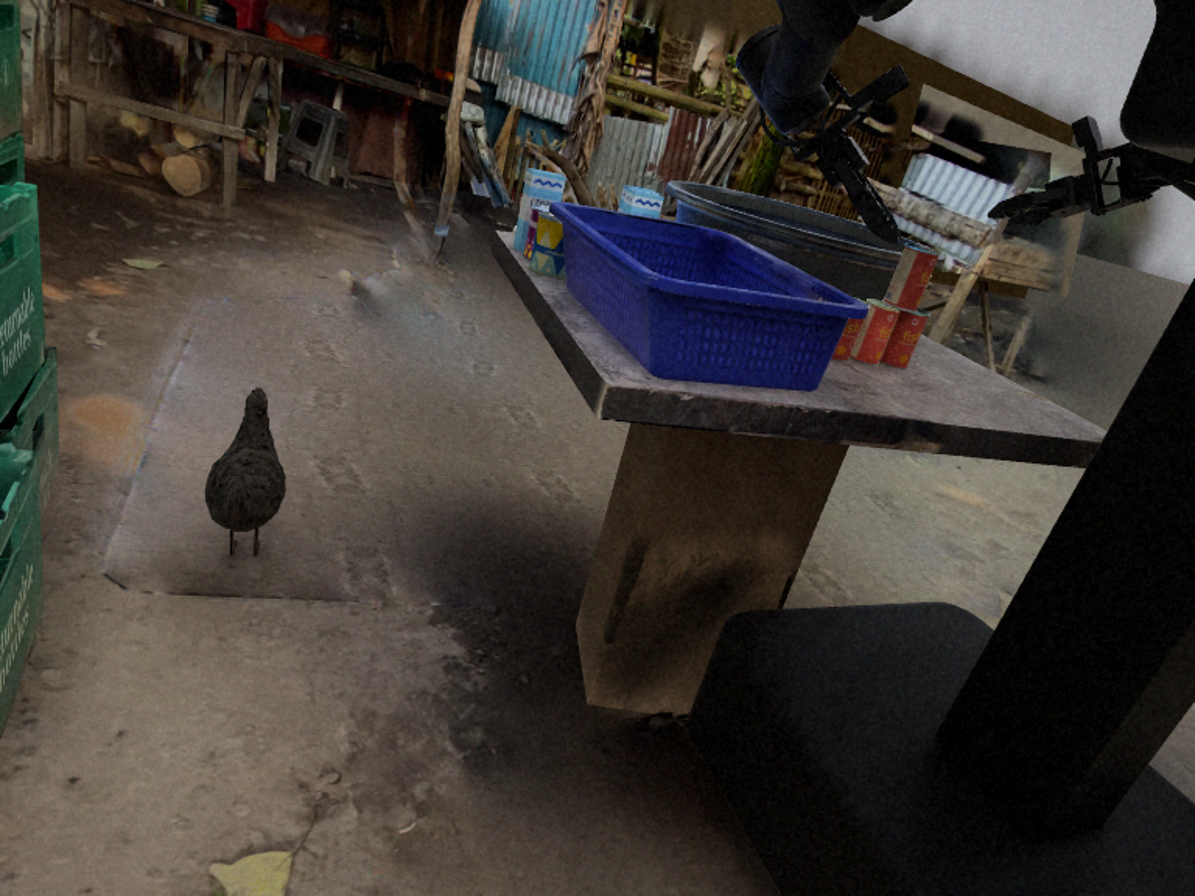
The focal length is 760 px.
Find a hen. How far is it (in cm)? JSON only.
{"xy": [243, 489], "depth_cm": 131.0}
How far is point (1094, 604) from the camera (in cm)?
89.4
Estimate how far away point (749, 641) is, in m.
1.198
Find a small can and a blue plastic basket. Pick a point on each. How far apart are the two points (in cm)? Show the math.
Small can: at (904, 282), depth ≈ 108.8 cm
Blue plastic basket: at (646, 274), depth ≈ 78.0 cm
Gap across the image ≈ 39.7 cm
Depth gap = 108.8 - 78.0 = 30.8 cm
Total distance = √(gap across the image² + depth gap²) = √(39.7² + 30.8²) = 50.2 cm
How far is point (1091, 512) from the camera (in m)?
0.902
